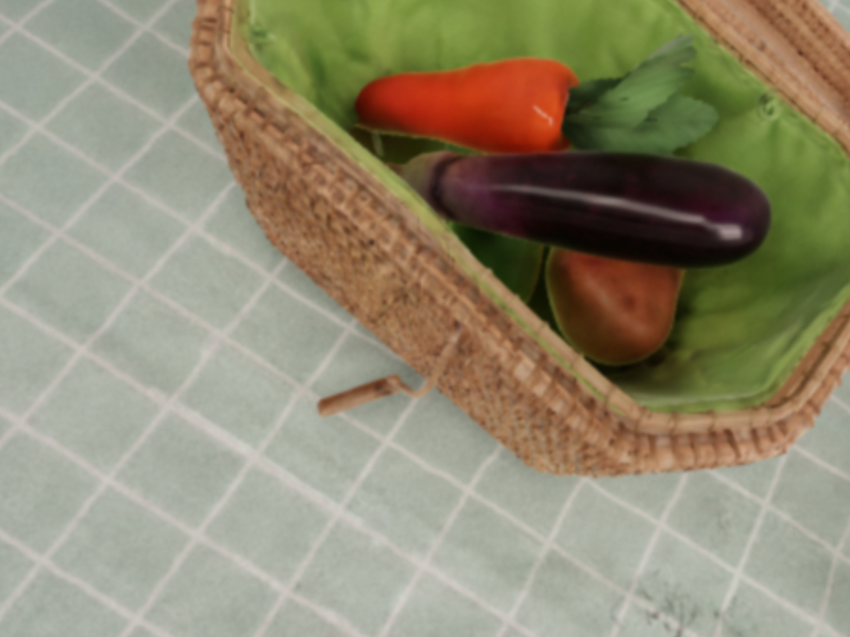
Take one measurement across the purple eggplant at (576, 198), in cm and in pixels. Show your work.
Real size: about 3.9 cm
Edge pixels: (570, 251), (583, 151)
Size in pixels = sqrt((583 - 570)^2 + (251 - 151)^2) = 101 px
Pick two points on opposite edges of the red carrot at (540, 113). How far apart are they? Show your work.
Real size: about 13.7 cm
Edge pixels: (388, 134), (683, 95)
Size in pixels = sqrt((683 - 388)^2 + (134 - 95)^2) = 298 px
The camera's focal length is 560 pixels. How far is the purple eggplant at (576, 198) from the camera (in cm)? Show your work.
Distance from the camera = focal length * real size / size in pixels = 560 * 3.9 / 101 = 21.6 cm
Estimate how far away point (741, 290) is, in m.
0.267
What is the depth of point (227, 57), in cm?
18.1
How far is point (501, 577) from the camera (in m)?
0.267
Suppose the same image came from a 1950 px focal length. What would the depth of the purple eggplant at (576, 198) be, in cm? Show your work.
Distance from the camera = focal length * real size / size in pixels = 1950 * 3.9 / 101 = 75.3 cm
